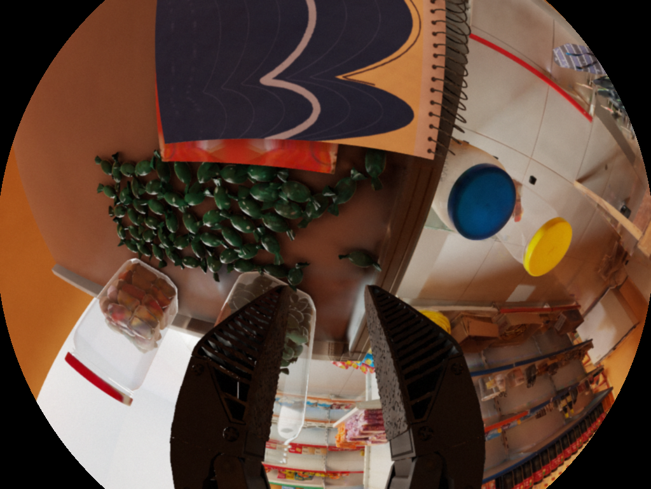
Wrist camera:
Tell me the distance between the camera and the yellow lid at (x=538, y=260). Answer: Roughly 267 mm
Can you tell how far the blue lid at (x=470, y=198) is from the camera? Answer: Roughly 261 mm
Compute the depth of the spiral notebook at (x=280, y=65) in camera coordinates. Answer: Roughly 105 mm
Which is at less depth: the clear jar at (x=116, y=351) or point (x=339, y=27)? Answer: Point (x=339, y=27)
